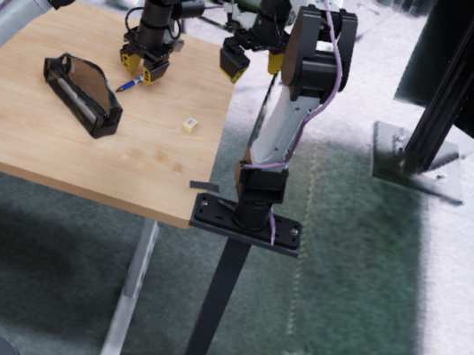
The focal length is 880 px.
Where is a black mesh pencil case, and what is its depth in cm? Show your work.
Pixel: (75, 91)
Endpoints: (58, 57), (117, 127)
Span in pixels = sqrt((117 - 58)**2 + (127 - 57)**2) = 92 px
True span ~ 18.9 cm
Distance from the camera = focal length * true span / span in pixels = 880 * 18.9 / 92 = 180.8 cm
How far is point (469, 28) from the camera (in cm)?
260.3
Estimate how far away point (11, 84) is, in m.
1.790
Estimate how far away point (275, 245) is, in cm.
162.6
